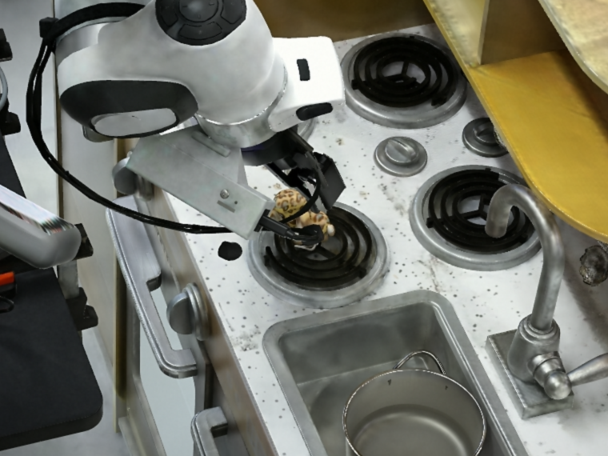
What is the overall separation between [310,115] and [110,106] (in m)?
0.19

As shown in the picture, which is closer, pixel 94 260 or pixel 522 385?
pixel 522 385

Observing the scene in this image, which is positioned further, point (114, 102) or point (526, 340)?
point (526, 340)

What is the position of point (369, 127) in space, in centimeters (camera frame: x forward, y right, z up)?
(240.8, 6.6, 10.1)

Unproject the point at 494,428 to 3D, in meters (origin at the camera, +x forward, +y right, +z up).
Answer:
(2.155, 0.172, -0.180)

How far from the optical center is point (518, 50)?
6.959 ft

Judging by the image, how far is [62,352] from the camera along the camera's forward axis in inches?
78.91

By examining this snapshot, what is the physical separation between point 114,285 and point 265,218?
2.259ft

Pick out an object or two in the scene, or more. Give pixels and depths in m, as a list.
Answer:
- hob knob (407, 154): 2.362 m
- oven knob (183, 314): 2.289 m
- tap spout (553, 274): 2.082 m
- metal pot (422, 400): 2.224 m
- tap lever (554, 385): 2.125 m
- dark mottled disc (594, 261): 2.198 m

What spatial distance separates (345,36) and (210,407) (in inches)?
16.54

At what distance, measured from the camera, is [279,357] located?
2191 mm

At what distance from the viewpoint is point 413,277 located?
2.27 metres

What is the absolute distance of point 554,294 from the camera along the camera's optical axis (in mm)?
2102

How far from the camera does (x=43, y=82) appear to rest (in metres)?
3.25

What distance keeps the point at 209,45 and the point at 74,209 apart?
100.9 cm

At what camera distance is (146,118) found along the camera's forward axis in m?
1.94

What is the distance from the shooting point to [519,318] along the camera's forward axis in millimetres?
2244

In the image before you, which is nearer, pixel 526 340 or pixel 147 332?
pixel 526 340
